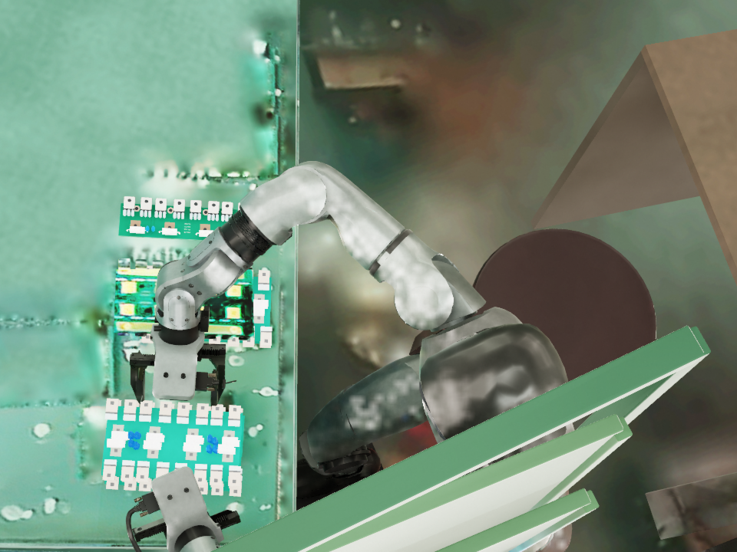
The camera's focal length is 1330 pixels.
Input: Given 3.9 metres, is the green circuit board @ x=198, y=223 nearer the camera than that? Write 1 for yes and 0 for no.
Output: 1
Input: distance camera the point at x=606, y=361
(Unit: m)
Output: 2.19 metres
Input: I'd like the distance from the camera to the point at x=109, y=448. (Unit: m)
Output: 1.63 metres
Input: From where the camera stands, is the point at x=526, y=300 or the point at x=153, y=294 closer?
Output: The point at x=153, y=294
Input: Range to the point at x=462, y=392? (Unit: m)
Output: 1.26 metres
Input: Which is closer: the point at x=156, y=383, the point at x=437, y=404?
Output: The point at x=437, y=404
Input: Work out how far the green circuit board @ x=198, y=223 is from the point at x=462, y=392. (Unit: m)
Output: 0.63 metres
